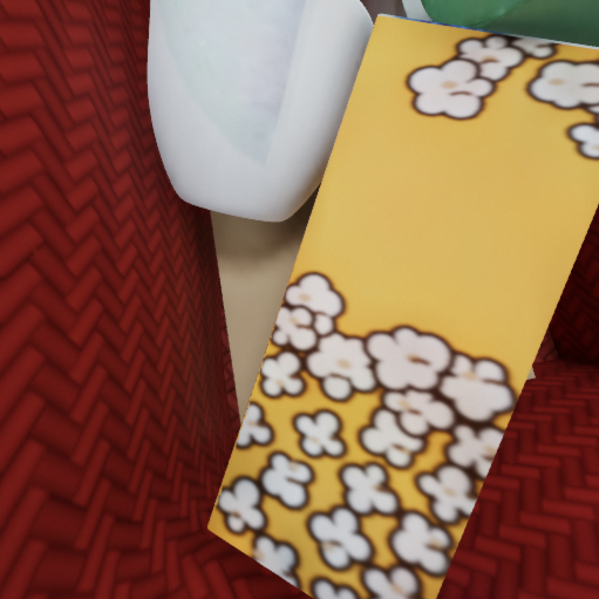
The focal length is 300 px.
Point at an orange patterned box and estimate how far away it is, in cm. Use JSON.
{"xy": [392, 481], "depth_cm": 7.3}
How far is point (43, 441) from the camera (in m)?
0.067
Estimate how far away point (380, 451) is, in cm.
7.5
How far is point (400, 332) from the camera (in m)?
0.080
